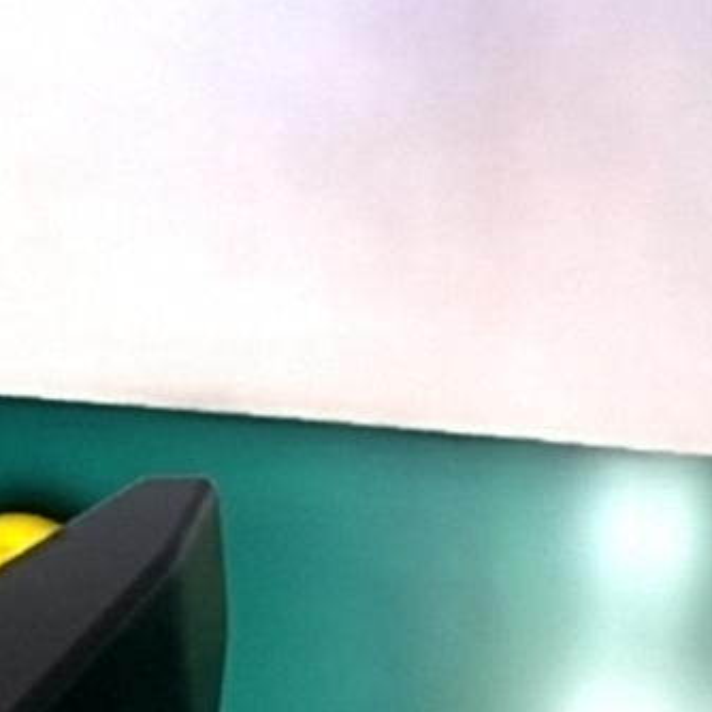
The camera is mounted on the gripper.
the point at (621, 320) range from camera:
19.1 cm.
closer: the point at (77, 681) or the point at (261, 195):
The point at (77, 681).
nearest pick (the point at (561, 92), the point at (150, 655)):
The point at (150, 655).
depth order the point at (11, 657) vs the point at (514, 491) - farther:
The point at (514, 491).
